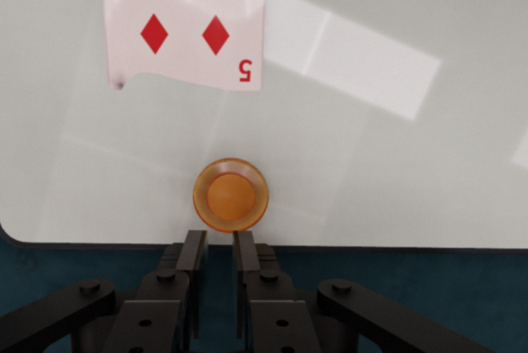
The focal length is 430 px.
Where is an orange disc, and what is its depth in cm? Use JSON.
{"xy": [242, 203], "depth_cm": 16.6}
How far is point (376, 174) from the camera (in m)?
0.172
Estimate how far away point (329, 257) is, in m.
0.185
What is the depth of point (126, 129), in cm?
16.4
